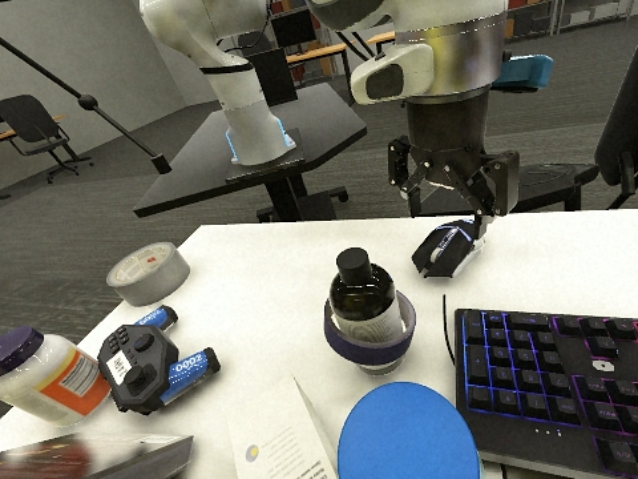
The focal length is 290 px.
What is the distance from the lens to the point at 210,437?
292 mm

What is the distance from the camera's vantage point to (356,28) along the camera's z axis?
0.266 metres

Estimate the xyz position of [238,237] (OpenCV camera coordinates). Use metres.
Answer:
(-0.148, -0.004, 0.578)

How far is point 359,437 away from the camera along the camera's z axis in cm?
13.0

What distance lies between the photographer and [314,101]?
139.1 cm

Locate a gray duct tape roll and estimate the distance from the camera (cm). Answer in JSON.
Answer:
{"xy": [148, 268], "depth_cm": 54.9}

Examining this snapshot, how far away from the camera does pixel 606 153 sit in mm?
958

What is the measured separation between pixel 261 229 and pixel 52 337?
1.031ft

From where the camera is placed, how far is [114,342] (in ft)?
1.231

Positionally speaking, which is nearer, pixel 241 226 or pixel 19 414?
pixel 19 414

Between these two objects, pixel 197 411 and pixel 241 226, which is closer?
pixel 197 411

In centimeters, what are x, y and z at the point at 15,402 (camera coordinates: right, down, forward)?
(-28.6, 15.6, 31.7)

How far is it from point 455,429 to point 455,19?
0.252m

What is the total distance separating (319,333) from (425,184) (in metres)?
1.837

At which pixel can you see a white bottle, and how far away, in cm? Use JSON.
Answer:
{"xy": [65, 387], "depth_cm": 33.3}

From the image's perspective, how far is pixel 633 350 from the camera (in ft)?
0.686

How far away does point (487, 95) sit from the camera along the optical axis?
0.785 ft

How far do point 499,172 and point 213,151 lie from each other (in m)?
1.059

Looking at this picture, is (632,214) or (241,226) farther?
(241,226)
